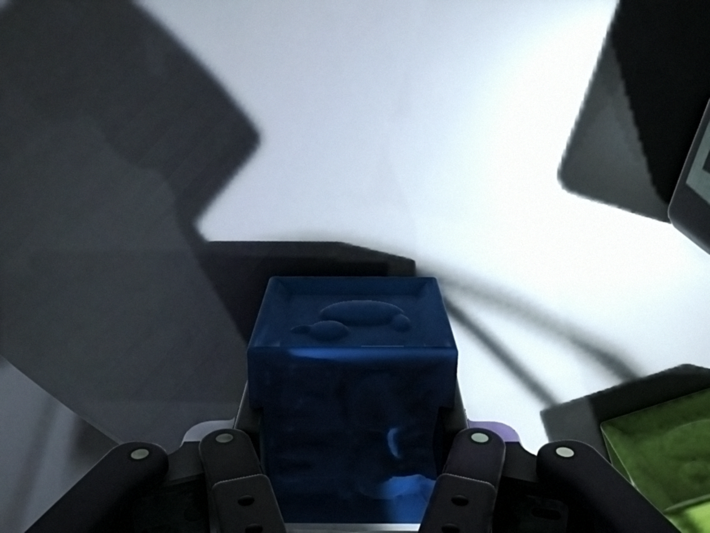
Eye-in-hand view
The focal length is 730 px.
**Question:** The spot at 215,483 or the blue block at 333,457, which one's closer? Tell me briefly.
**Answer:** the spot at 215,483

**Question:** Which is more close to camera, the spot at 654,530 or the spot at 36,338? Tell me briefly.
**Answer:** the spot at 654,530

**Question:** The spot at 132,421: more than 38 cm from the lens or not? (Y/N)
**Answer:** N.

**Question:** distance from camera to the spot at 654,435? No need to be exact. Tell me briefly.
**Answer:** The camera is 25 cm from the spot at 654,435.

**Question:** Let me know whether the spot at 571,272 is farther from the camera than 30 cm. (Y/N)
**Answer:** N.

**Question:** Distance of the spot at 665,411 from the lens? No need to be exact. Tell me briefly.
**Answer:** Looks like 26 cm.

